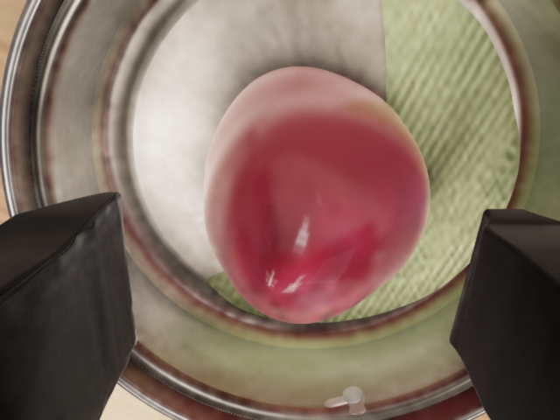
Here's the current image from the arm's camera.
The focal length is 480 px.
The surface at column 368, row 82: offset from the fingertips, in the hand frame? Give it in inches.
right: 0.6, up: 0.9 and forward: 1.5
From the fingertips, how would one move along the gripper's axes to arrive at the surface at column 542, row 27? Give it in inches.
right: 1.6, up: 1.3 and forward: 0.8
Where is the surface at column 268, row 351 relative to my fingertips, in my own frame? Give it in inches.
left: 0.2, down: 1.4 and forward: 1.1
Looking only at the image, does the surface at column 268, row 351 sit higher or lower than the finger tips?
lower
